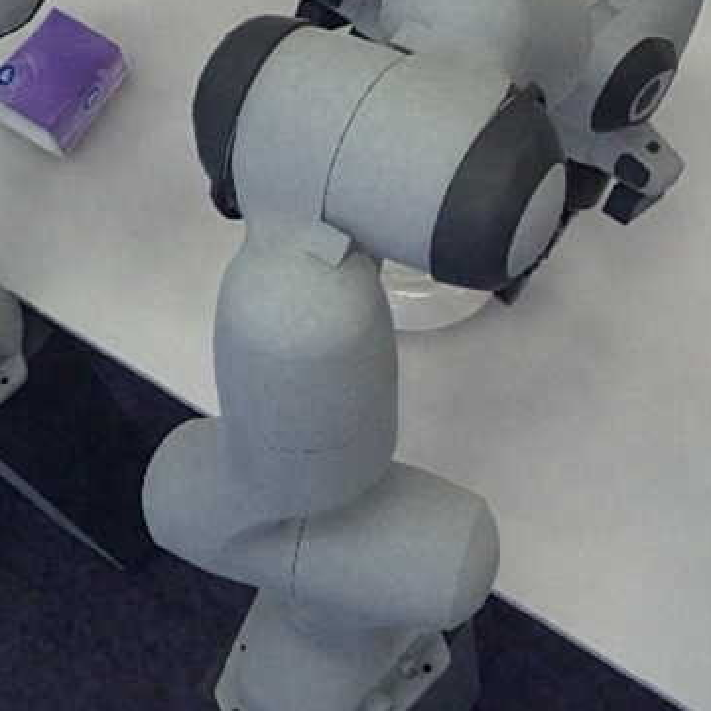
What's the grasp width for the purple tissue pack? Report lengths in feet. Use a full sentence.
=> To fit around the purple tissue pack, the fingers should spread 0.3 feet.
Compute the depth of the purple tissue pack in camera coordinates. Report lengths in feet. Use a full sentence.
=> From where the picture was taken, the purple tissue pack is about 4.9 feet away.
